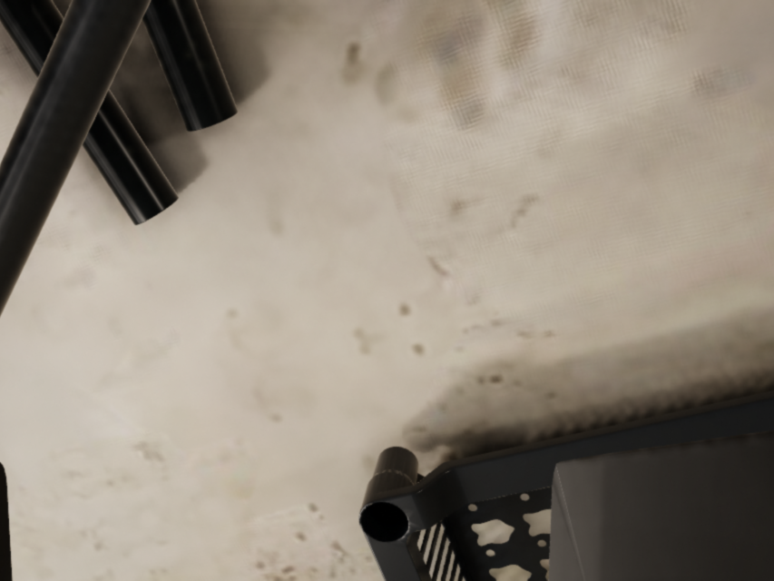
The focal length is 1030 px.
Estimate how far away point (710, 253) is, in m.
0.322
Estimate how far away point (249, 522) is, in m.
0.402
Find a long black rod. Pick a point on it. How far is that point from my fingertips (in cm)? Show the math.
Where the fingertips would meet: at (280, 535), depth ≈ 9.2 cm
Long black rod: at (116, 149), depth ≈ 32.7 cm
Forward = object depth - fingertip depth = 32.7 - 9.2 = 23.5 cm
Right of the fingertips ≈ -6.4 cm
Down from the fingertips ≈ -6.7 cm
Straight-line distance = √(forward² + right² + down²) = √(23.5² + (-6.4)² + (-6.7)²) = 25.3 cm
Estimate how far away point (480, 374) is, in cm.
35.5
